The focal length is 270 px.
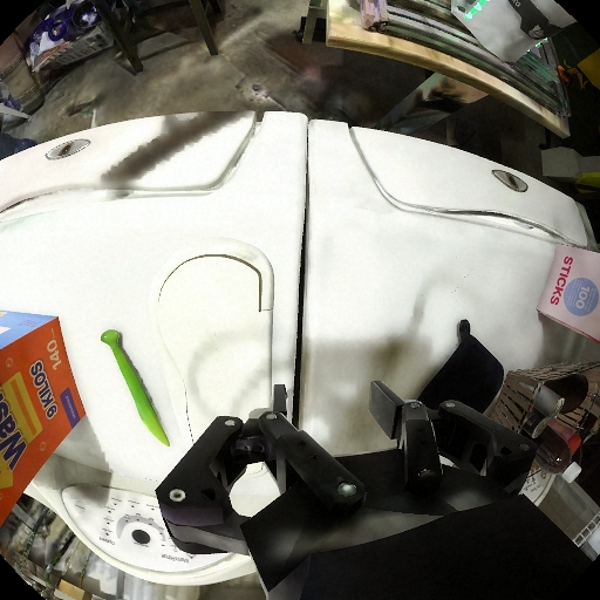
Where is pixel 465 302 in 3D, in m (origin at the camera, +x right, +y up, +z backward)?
(0.215, -0.004, -0.306)

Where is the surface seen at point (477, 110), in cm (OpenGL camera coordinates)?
(100.1, 106.7, -102.9)

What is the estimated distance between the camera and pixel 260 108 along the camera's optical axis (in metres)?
0.975

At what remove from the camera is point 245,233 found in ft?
0.820

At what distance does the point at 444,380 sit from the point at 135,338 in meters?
0.387

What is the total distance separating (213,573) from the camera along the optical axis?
0.237 metres

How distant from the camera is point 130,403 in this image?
0.945 ft

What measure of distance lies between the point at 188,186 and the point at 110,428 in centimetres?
34.8

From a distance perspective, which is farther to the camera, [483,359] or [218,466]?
[483,359]

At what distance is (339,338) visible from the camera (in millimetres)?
296

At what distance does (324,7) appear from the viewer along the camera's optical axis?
26.7 centimetres

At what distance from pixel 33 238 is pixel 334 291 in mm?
385

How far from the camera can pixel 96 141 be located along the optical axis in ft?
0.818

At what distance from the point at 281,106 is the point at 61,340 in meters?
1.185

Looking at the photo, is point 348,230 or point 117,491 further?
point 117,491

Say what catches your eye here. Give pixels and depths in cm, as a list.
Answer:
- green utensil (110, 340): 24.6 cm
- washer door (175, 158): 25.2 cm
- slatted basket (508, 391): 33.0 cm
- wooden stool (199, 9): 55.0 cm

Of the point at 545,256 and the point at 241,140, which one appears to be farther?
the point at 545,256

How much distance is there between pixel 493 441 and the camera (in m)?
0.077
